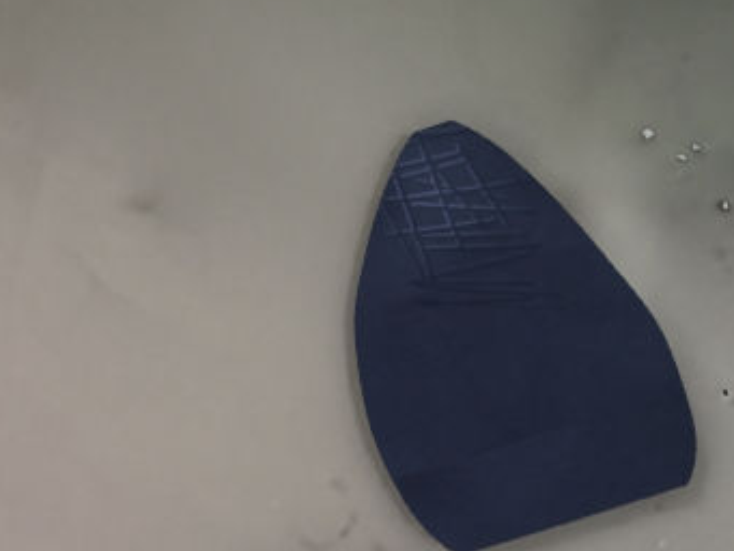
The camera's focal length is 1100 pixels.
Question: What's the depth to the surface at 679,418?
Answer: 25.1 centimetres

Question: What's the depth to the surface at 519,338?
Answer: 26.3 centimetres

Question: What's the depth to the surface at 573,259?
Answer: 26.7 centimetres

